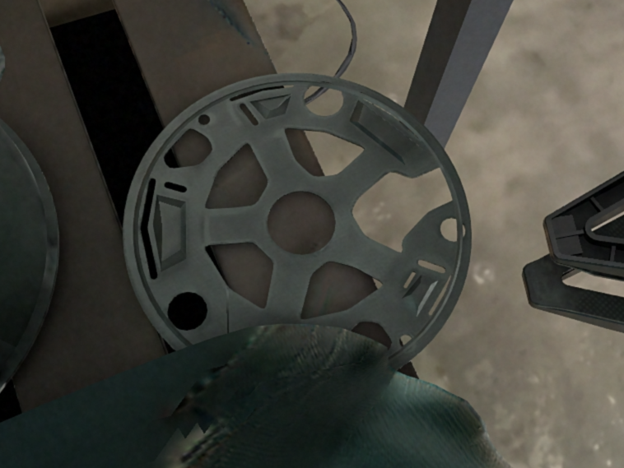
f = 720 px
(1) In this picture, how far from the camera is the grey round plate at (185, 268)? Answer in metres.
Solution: 0.200
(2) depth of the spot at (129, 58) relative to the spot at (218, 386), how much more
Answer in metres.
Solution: 0.084
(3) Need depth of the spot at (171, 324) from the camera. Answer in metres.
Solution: 0.194
